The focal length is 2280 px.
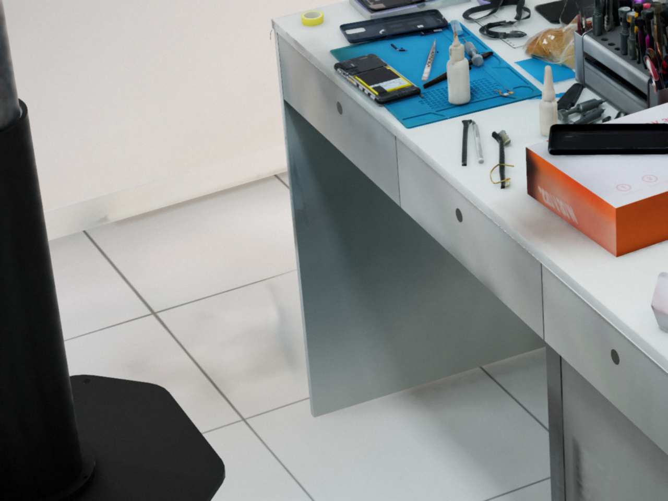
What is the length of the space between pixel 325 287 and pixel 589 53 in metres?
0.824

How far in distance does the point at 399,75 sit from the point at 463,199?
36.2cm

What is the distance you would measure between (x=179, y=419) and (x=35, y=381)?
0.326 meters

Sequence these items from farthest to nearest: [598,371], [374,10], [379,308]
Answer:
[379,308] → [374,10] → [598,371]

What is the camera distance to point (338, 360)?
4.120 m

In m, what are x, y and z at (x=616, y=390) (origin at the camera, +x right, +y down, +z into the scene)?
(0.363, 0.180, 2.936)

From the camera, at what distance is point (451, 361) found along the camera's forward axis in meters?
4.227

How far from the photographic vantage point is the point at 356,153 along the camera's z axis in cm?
358.7

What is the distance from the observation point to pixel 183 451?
3.354 meters

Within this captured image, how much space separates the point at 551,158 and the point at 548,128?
216mm

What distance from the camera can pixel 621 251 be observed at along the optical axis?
3.004m

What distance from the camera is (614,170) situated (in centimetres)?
306.1

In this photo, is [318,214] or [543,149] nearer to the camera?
[543,149]

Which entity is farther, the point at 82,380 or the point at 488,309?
the point at 488,309

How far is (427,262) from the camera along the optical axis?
13.476 ft

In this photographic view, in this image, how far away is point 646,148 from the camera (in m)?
3.089

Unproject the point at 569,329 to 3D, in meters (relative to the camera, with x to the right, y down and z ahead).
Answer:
(0.312, 0.105, 3.019)
